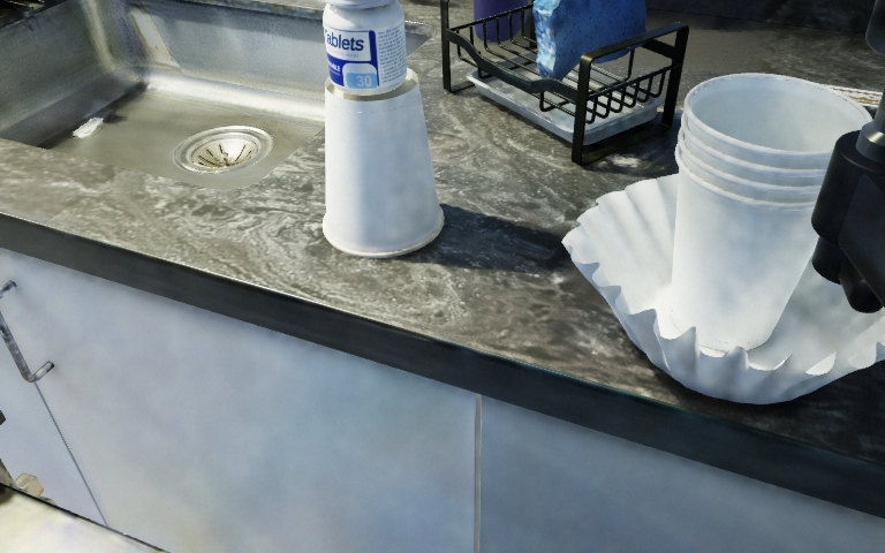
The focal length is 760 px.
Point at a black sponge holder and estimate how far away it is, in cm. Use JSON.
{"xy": [588, 58], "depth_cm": 55.2}
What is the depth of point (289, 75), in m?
1.009
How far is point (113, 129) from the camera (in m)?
1.008
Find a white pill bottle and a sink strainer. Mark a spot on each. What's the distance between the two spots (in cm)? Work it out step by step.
White pill bottle: at (371, 42), depth ≈ 44.4 cm
Sink strainer: at (231, 150), depth ≈ 99.7 cm
Difference in the image plane ≈ 23.8 cm
Depth difference = 99.7 − 44.4 = 55.3 cm
Straight-line distance = √(difference in the image plane² + depth difference²) = √(23.8² + 55.3²) = 60.2 cm
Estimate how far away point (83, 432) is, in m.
0.770
